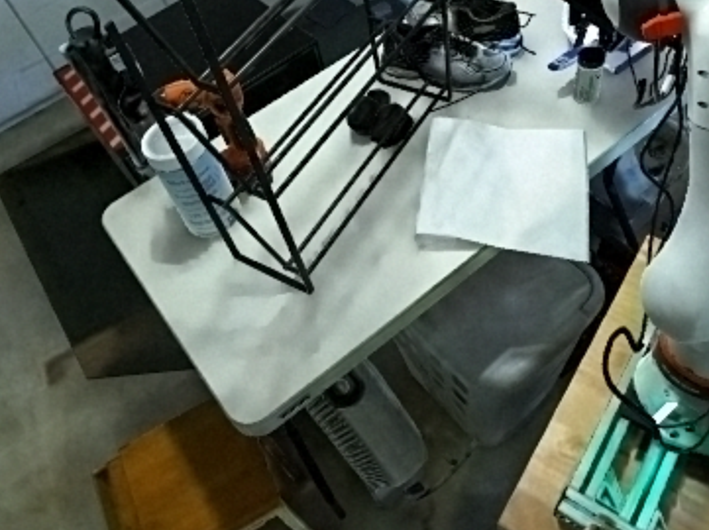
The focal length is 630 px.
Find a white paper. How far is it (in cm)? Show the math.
Location: (491, 185)
Edge pixels: (422, 178), (589, 196)
Apparent size = √((589 − 422)² + (196 − 178)²) = 168 px
Actual size ≈ 29.4 cm
Depth = focal length × actual size / apparent size = 630 × 29.4 / 168 = 110.2 cm
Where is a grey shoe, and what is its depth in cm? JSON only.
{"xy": [466, 75], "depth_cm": 128.5}
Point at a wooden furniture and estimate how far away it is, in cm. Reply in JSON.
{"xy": [183, 519], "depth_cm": 120.5}
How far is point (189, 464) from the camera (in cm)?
125.7
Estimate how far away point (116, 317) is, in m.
2.16
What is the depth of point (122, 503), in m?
1.26
